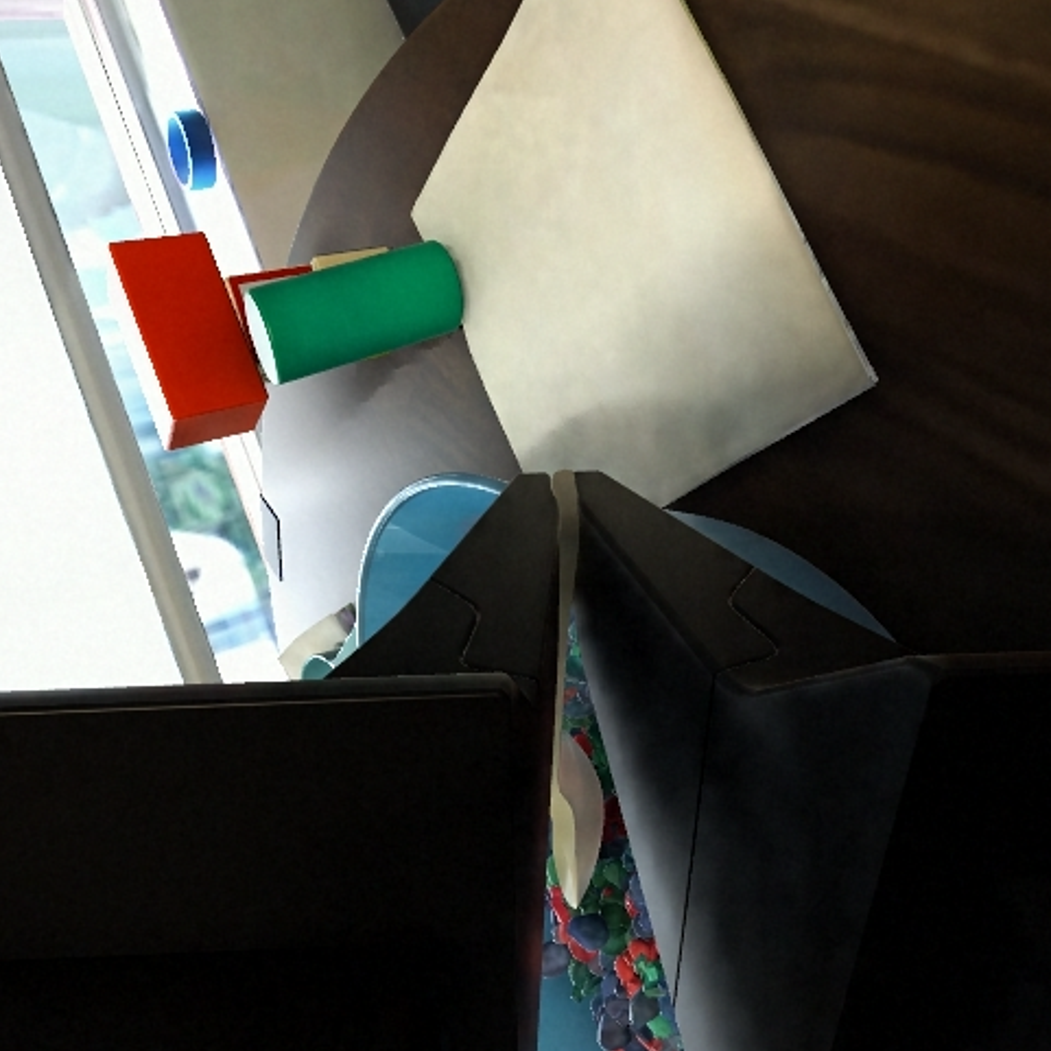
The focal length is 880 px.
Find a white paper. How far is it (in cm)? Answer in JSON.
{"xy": [667, 267], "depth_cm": 19.4}
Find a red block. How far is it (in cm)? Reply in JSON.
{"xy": [199, 363], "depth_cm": 26.5}
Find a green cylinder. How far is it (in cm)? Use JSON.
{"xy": [304, 326], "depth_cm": 24.8}
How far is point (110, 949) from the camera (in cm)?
4.1
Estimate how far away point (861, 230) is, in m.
0.16
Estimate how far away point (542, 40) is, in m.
0.21
